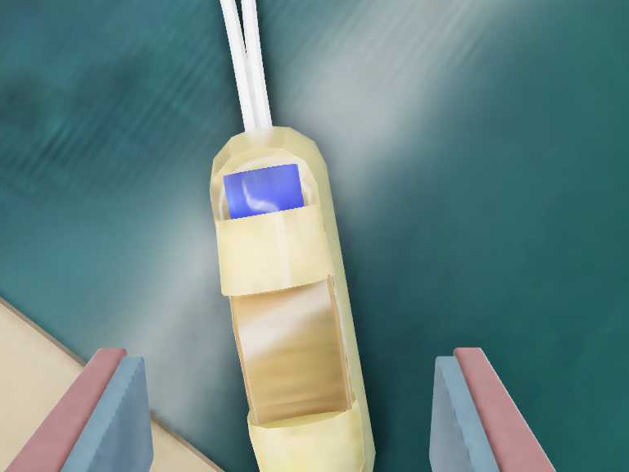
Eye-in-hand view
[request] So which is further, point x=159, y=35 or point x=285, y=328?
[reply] point x=159, y=35
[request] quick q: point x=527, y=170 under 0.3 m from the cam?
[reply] Yes
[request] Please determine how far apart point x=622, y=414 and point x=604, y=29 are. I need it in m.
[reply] 0.10
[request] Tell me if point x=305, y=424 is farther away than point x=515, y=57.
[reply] No
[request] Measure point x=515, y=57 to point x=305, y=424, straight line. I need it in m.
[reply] 0.10
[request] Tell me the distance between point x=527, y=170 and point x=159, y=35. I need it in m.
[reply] 0.10
